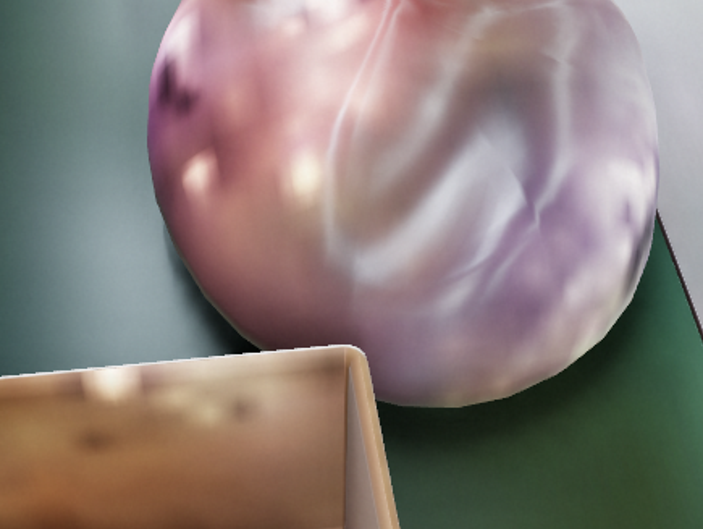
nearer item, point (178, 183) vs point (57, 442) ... point (57, 442)
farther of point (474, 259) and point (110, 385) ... point (474, 259)
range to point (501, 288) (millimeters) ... 200
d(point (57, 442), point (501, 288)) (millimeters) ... 65
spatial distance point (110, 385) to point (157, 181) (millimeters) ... 63
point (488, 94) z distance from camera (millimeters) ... 213
